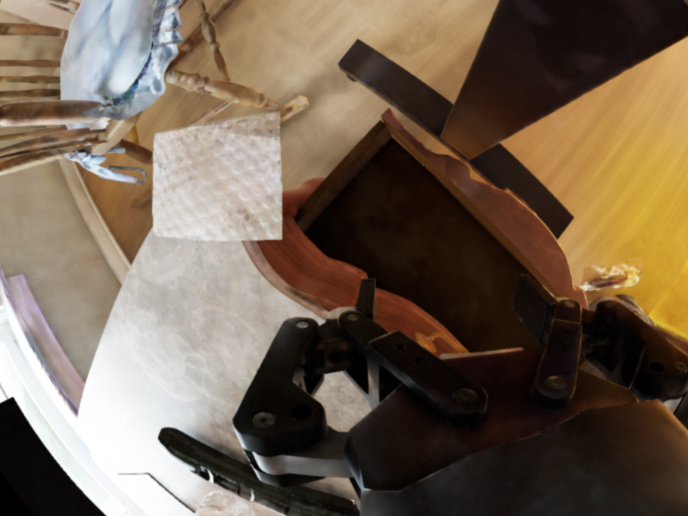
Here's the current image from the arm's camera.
Query: What lateral offset do the fingertips have to make up to be aligned with the square textured sheet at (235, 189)?
(a) 13 centimeters left (b) 13 centimeters right
Result: a
Query: Figure out if the end effector must move up or down in its own image frame to point at the square textured sheet.
(a) up (b) down
Result: a
Query: In the photo, does the spot at (203, 327) appear to the left of the hand?
(a) Yes (b) No
Result: a
Query: Which way is the spot at (376, 269), left or right of the gripper jaws?
(a) right (b) left
Result: b
